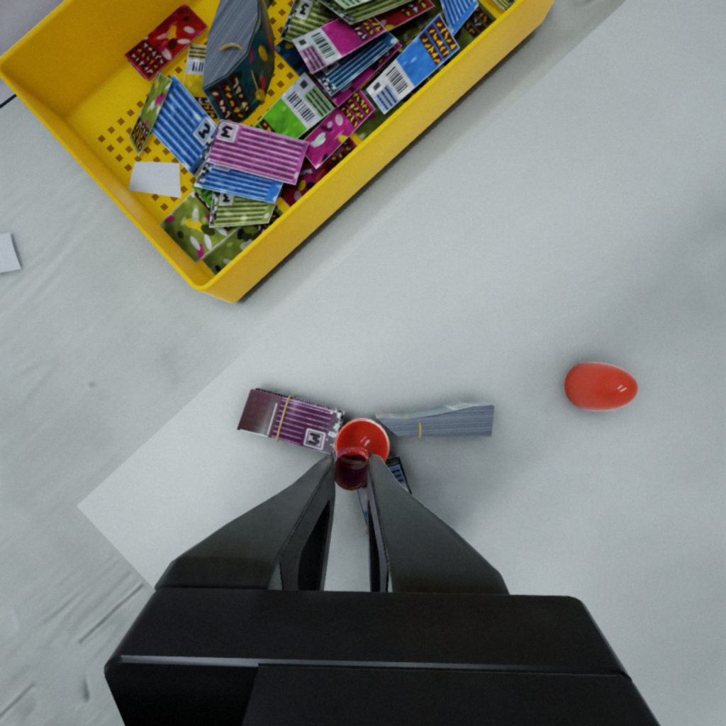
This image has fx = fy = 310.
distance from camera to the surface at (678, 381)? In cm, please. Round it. 17 centimetres.
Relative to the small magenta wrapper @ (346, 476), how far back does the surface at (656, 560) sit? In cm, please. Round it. 4 centimetres.
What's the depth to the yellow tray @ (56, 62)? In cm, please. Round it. 15 centimetres.
